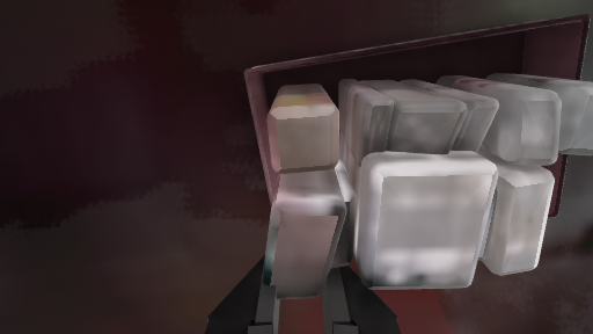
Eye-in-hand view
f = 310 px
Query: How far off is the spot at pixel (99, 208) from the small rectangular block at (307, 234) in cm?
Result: approx. 16.2 centimetres
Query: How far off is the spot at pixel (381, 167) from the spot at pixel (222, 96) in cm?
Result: approx. 11.1 centimetres
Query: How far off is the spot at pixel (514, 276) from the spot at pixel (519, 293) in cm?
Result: approx. 1.7 centimetres
